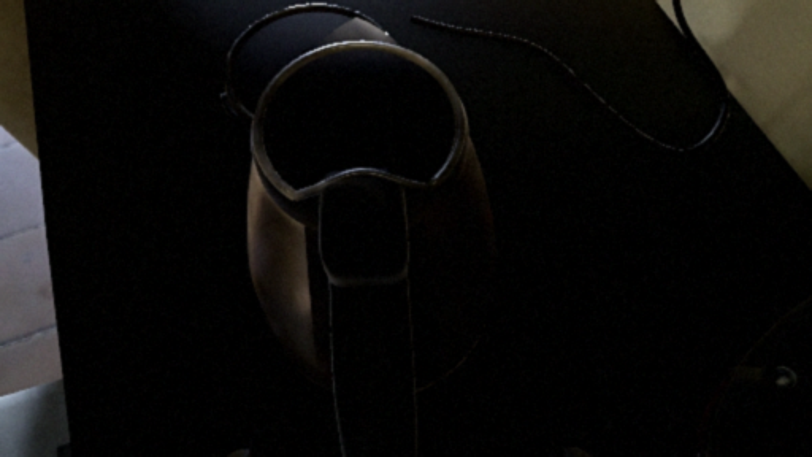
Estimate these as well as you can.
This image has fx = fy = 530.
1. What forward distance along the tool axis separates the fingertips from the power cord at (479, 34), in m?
0.433 meters.
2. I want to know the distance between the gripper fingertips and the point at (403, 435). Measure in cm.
9.7 centimeters.
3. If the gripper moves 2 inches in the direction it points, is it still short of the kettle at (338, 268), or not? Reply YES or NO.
YES.
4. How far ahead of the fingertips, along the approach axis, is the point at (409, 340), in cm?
8.6 centimeters.
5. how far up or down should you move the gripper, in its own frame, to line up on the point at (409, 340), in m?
Down by 0.019 meters.
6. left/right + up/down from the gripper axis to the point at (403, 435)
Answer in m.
Left by 0.001 meters / down by 0.055 meters.
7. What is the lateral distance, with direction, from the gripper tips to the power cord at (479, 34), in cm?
Right by 7.1 centimeters.
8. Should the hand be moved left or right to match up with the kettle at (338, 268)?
Left.
